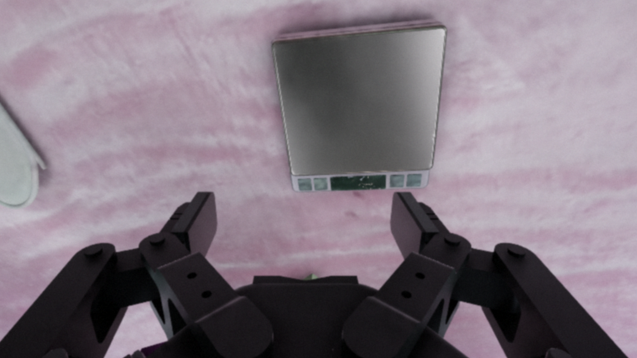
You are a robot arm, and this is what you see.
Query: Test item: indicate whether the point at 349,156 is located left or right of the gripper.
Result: right
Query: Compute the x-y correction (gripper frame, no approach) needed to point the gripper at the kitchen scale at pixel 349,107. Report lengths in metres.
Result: right by 0.029; up by 0.038
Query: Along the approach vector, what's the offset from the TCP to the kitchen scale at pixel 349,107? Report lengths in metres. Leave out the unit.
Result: 0.056
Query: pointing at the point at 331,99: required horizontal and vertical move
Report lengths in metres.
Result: right by 0.018; up by 0.042
